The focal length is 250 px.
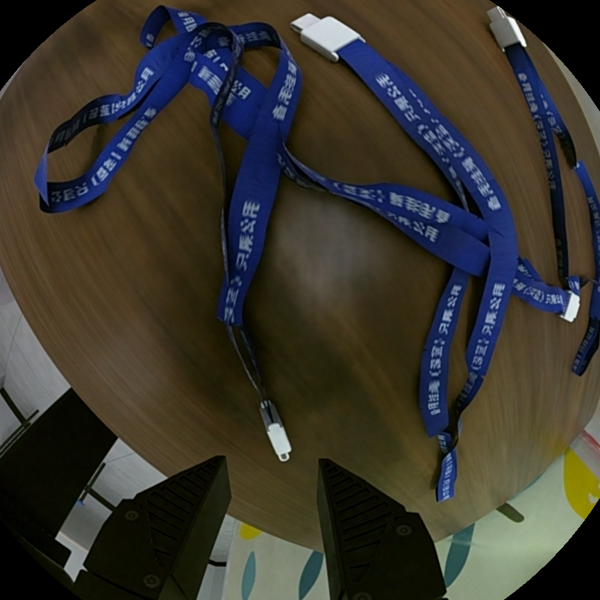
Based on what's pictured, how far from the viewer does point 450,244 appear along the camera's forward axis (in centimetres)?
11.6

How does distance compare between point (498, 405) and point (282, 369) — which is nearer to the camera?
point (282, 369)

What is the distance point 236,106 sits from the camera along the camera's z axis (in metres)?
0.10

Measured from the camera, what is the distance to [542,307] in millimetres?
124

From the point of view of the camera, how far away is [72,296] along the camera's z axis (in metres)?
0.13

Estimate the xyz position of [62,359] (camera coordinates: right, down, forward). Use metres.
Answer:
(-0.207, 0.051, 0.143)

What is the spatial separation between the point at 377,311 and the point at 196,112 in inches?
5.97

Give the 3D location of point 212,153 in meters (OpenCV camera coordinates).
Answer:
(-0.045, -0.077, 0.110)

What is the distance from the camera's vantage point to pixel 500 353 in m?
0.15

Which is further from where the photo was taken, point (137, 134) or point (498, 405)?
point (498, 405)

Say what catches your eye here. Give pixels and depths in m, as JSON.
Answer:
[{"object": "white clip", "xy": [328, 41], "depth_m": 0.082}, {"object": "blue lanyard", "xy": [432, 223], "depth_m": 0.117}]

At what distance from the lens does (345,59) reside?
0.09 metres

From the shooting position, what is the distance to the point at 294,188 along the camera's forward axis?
117mm

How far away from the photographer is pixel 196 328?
0.448 ft

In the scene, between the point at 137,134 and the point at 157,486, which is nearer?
the point at 157,486

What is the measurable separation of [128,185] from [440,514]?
20.12 inches

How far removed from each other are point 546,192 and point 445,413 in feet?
0.63

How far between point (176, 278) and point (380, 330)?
0.396 feet
